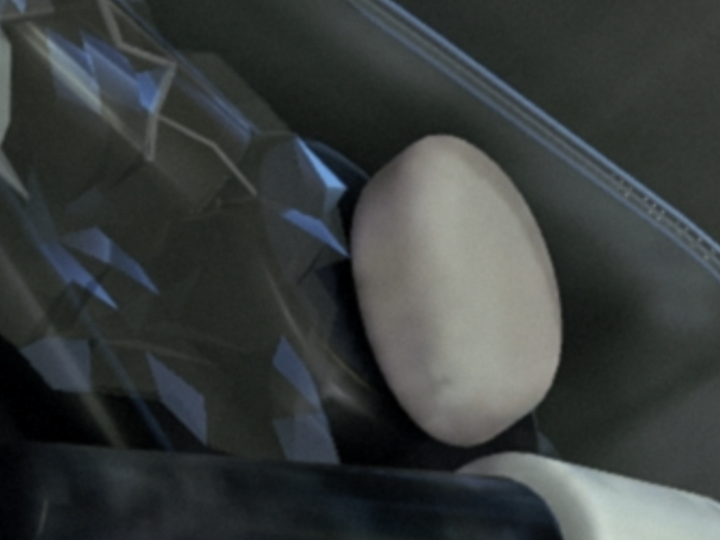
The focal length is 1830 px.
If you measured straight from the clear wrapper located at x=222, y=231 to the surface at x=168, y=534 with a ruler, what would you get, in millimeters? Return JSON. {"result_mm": 43}
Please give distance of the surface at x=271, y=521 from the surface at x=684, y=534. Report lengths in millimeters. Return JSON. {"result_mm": 61}
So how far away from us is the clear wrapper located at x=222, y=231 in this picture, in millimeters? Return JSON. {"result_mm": 211}
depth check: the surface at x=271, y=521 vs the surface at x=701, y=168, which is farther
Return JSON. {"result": "surface at x=701, y=168"}
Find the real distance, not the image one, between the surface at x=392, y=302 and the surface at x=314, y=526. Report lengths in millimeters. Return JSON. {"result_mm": 40}
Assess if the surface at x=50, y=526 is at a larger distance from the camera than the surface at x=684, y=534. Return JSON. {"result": false}
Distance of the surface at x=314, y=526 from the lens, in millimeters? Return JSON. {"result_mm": 192}
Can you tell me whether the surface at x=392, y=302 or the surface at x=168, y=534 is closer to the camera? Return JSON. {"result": "surface at x=168, y=534"}
